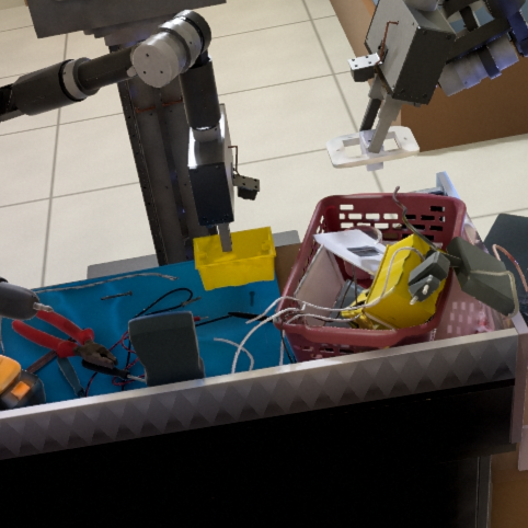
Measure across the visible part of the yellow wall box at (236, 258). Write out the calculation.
True span ≈ 10.9 cm
Edge pixels: (195, 265), (275, 252)
Span in pixels = sqrt((275 - 195)^2 + (265 - 252)^2) = 81 px
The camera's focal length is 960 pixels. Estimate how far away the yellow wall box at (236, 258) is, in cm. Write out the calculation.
Depth = focal length * true span / span in pixels = 960 * 10.9 / 81 = 129.2 cm
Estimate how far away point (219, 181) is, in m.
1.140
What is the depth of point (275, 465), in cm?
116.3
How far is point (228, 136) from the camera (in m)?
1.239
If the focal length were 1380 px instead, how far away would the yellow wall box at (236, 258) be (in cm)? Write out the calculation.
Depth = focal length * true span / span in pixels = 1380 * 10.9 / 81 = 185.7 cm
